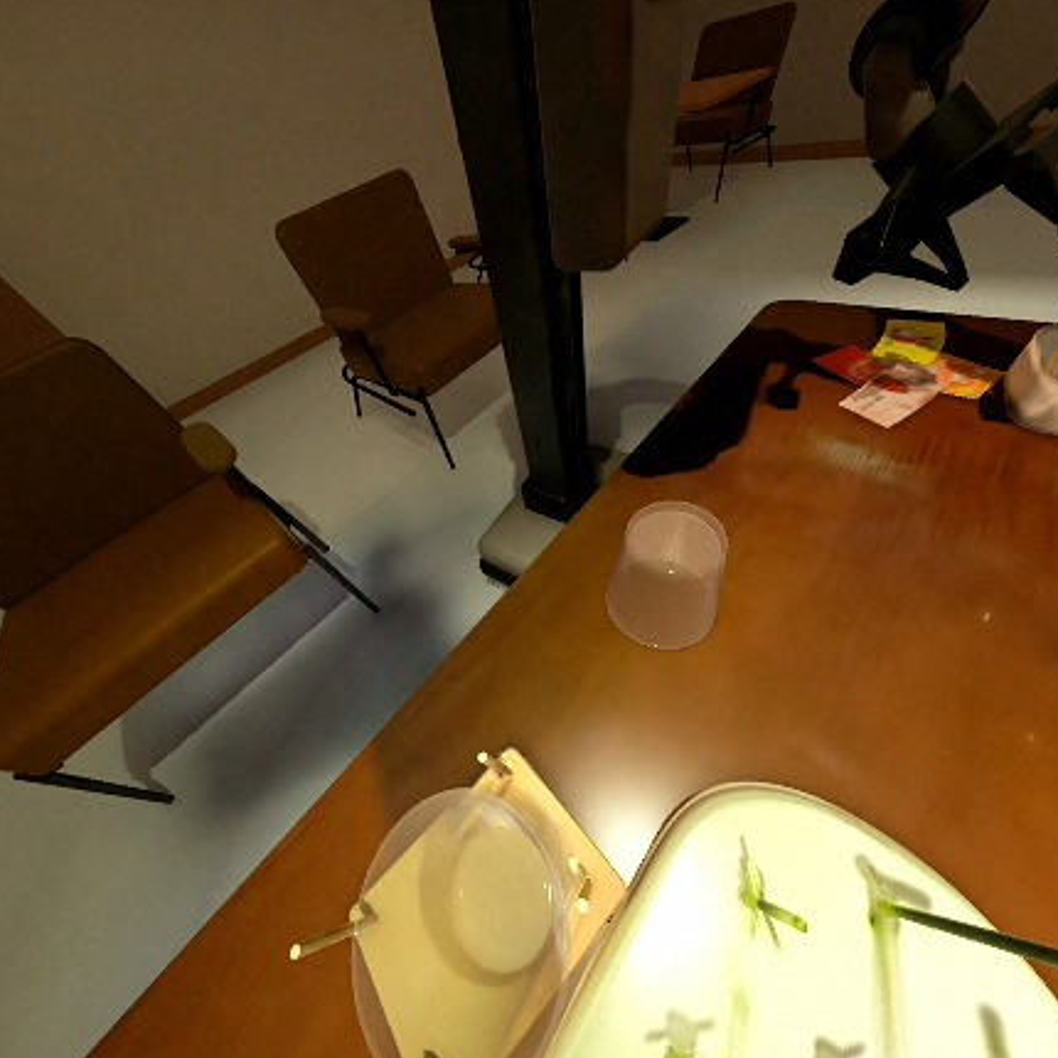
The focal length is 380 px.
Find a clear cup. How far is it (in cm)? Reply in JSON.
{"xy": [451, 963], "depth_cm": 20.4}
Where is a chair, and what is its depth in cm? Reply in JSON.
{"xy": [38, 515], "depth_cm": 89.5}
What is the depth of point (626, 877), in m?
0.246
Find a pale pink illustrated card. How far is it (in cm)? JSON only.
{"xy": [921, 380], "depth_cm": 43.5}
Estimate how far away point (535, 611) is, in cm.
37.3
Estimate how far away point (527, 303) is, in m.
0.578
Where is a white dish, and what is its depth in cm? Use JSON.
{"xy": [1024, 397], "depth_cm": 37.2}
